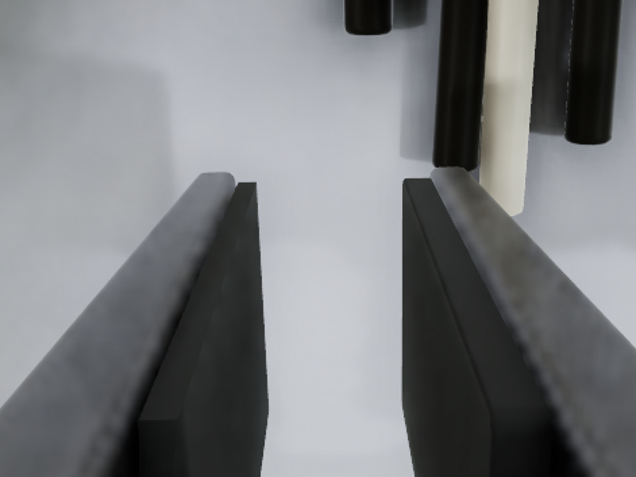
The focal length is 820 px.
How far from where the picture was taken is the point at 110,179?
0.13 m

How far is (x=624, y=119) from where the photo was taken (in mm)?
128

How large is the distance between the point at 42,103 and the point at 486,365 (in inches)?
4.00

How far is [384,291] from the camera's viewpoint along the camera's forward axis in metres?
0.14

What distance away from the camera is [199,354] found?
0.160 feet

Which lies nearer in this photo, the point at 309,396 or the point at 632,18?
the point at 632,18

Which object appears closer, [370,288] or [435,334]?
[435,334]

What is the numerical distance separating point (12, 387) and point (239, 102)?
0.06 m

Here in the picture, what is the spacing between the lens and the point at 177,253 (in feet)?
0.21

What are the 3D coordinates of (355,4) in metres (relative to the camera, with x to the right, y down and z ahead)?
(0.005, -0.033, 0.116)

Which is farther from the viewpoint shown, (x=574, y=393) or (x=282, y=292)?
(x=282, y=292)

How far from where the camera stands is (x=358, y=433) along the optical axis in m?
0.15

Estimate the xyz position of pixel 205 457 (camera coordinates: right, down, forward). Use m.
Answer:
(-0.007, 0.013, 0.050)

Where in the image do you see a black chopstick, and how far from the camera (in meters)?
(469, 103), 0.120 meters

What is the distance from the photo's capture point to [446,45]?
0.390ft

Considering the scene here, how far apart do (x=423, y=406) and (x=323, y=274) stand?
6.5 cm

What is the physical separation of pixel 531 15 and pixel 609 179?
32mm

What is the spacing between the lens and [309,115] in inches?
5.05
